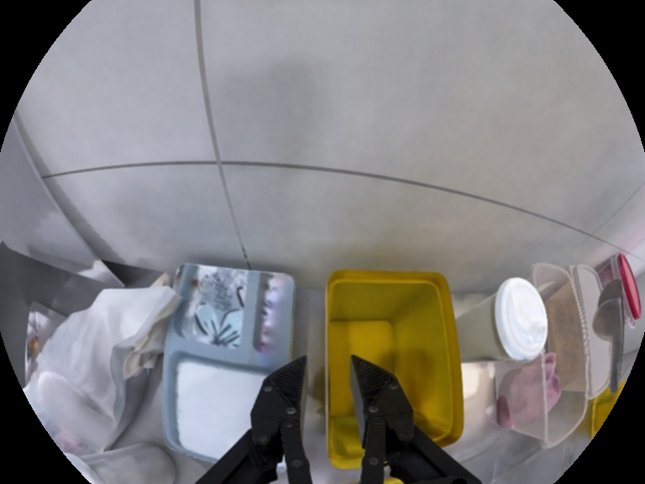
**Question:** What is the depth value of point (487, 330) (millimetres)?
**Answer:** approximately 163 mm

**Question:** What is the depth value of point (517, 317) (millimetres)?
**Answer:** approximately 147 mm

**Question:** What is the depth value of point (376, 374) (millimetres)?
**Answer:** approximately 129 mm

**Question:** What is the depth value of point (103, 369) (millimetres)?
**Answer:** approximately 130 mm

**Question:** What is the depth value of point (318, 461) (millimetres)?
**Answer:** approximately 172 mm

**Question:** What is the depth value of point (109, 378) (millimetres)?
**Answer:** approximately 129 mm

